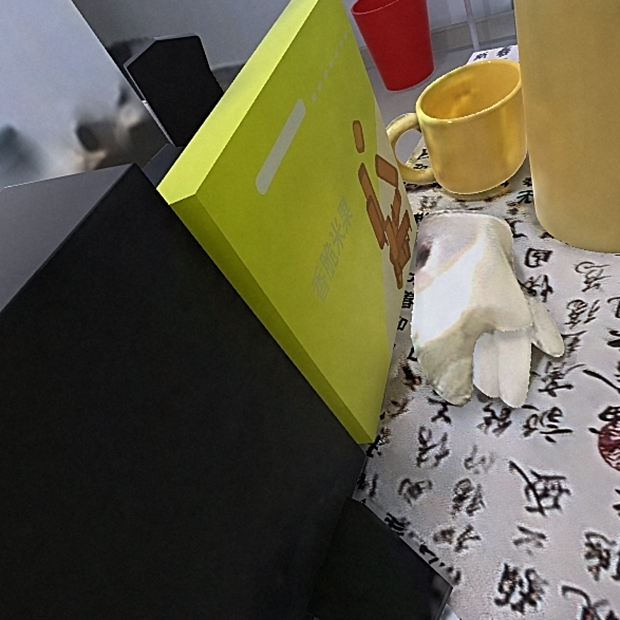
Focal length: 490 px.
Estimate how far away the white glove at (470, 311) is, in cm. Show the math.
Actual size: about 8.1 cm
Edges: (412, 340), (520, 288)
Size in pixels = sqrt((520 - 412)^2 + (340 - 288)^2) = 120 px
Distance = focal length * actual size / size in pixels = 490 * 8.1 / 120 = 33.1 cm
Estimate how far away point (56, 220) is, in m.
0.151
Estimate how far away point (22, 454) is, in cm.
13.3
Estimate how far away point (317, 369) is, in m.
0.259
